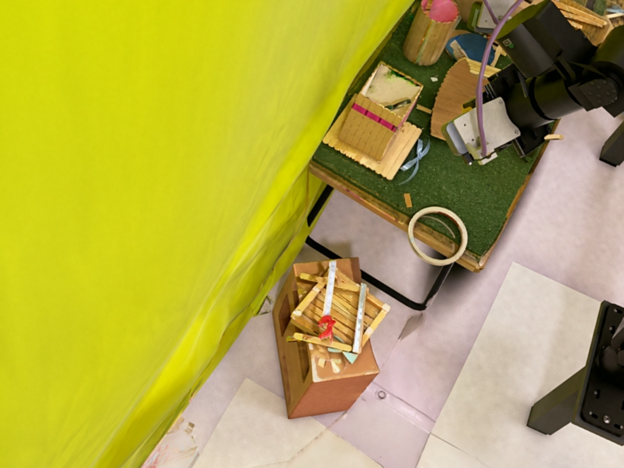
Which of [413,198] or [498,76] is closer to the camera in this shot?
[498,76]

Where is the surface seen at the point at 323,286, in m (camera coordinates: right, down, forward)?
(0.018, 0.082, 1.411)

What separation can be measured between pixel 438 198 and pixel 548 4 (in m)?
0.499

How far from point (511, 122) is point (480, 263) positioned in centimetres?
36.8

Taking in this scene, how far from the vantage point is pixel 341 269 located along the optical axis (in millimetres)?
1438

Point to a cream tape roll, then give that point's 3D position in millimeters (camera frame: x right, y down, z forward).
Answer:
(442, 209), at (201, -37, 1404)

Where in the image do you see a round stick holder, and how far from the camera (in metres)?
(429,44), 1.510 metres

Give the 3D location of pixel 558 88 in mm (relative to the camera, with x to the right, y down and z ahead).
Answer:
(271, -159, 1006)

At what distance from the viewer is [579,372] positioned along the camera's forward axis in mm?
1434

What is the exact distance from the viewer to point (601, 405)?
1311mm

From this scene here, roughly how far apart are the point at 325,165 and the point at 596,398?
52.9 centimetres

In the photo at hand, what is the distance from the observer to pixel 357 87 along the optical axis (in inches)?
59.42

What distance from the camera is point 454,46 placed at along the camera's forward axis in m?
1.585

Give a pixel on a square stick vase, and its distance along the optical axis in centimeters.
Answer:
(367,143), 141.8 centimeters

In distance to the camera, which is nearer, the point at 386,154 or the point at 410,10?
the point at 386,154

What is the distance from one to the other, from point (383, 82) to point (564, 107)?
440mm

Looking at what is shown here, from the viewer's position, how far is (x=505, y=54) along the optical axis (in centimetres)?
160.4

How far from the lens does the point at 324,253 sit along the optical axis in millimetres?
1649

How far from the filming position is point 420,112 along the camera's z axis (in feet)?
4.955

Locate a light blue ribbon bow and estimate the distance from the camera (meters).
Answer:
[424,152], 1.469 meters
